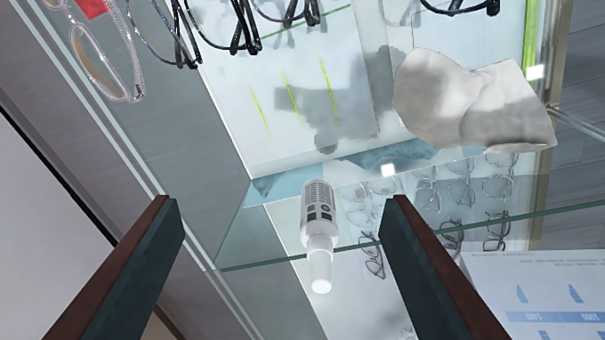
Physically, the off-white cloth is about 13.0 cm in length.
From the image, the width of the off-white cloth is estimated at 6.8 cm.
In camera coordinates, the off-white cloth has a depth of 21.3 cm.
